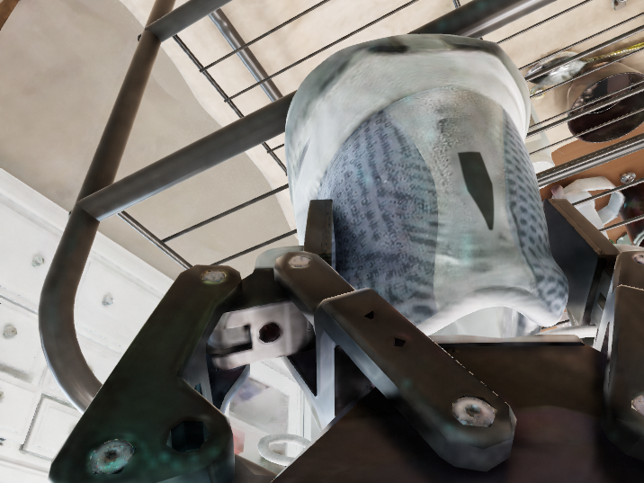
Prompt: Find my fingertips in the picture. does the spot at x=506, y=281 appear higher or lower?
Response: lower

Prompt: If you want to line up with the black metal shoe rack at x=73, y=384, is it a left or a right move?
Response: left

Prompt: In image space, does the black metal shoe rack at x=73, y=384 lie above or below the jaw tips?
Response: below

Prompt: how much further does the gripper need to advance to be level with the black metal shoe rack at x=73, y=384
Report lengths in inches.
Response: ~0.7 in

